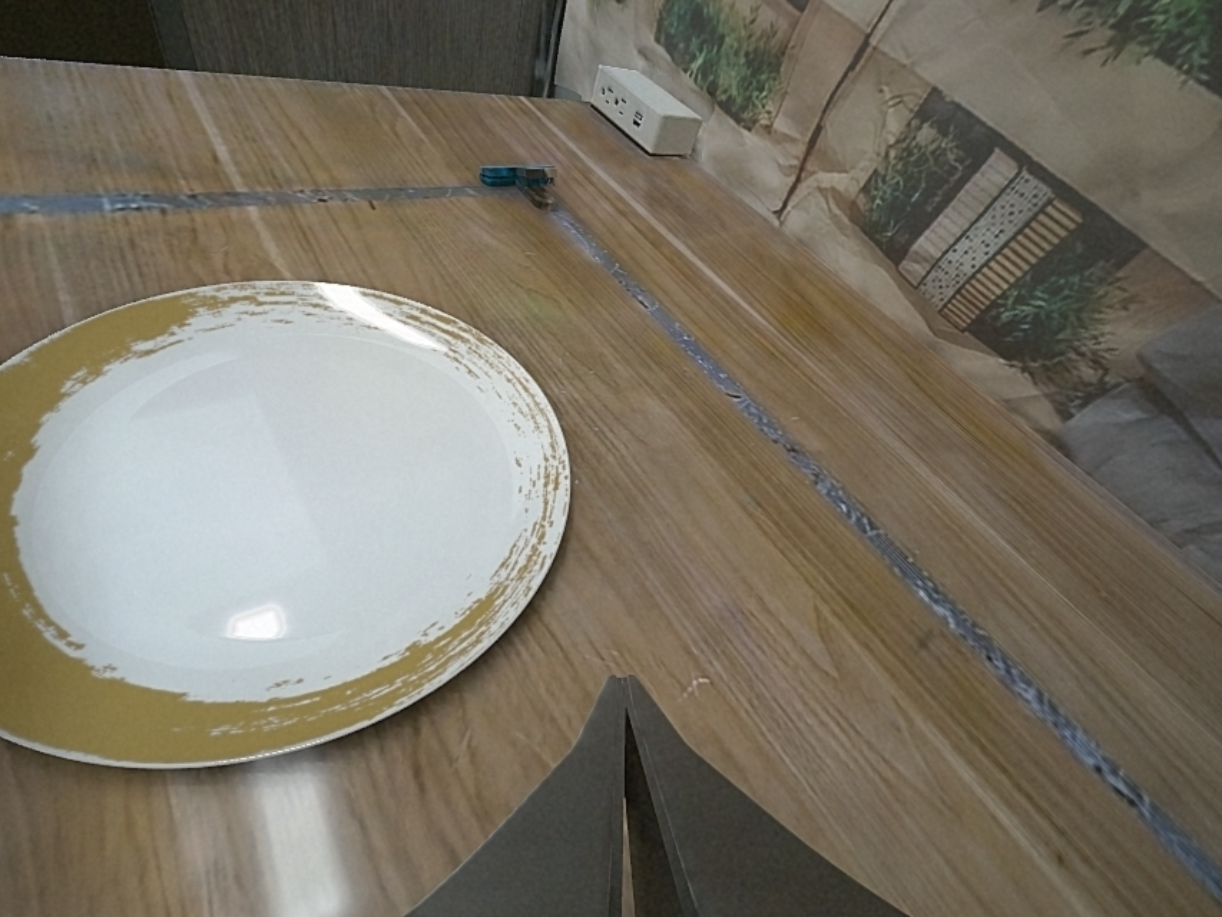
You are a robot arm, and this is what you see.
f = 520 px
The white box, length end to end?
Around 15.5 cm long.
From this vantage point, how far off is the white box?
Around 62.8 cm.
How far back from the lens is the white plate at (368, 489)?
The depth is 25.8 cm.
